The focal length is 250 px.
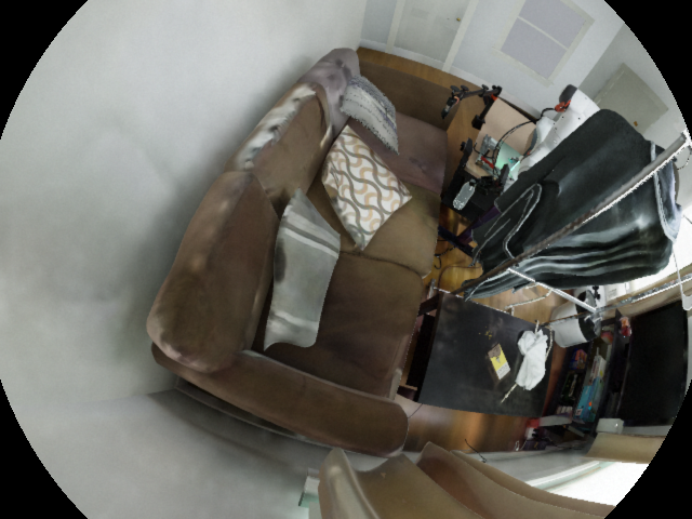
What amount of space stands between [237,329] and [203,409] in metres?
0.76

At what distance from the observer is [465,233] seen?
1.56 meters

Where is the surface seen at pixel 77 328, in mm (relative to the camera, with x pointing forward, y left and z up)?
(451, 856, -219)

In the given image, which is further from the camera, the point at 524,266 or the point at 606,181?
the point at 524,266

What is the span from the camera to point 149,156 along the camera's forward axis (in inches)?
25.20

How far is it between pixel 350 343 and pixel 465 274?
3.741 feet

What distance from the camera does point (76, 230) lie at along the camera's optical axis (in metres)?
0.42

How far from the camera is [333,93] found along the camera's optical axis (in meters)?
1.19

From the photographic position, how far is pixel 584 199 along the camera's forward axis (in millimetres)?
458

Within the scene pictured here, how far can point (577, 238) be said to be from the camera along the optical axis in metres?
0.52

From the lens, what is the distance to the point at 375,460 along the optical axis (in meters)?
1.08

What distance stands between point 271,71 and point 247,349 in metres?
1.53

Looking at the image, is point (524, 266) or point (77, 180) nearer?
point (77, 180)

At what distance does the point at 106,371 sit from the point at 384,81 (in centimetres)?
226.7

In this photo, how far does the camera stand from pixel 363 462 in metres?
1.02

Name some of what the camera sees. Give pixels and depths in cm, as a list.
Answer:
- book [501,362]: 106.8 cm
- striped pillow [307,241]: 101.6 cm
- patterned pillow [364,190]: 117.1 cm
- white cloth [529,378]: 101.1 cm
- fringed pillow [364,109]: 124.9 cm
- clothes rack [622,191]: 31.4 cm

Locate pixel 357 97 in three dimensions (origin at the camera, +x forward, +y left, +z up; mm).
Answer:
(1237, -65, 923)

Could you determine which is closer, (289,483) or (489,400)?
(289,483)
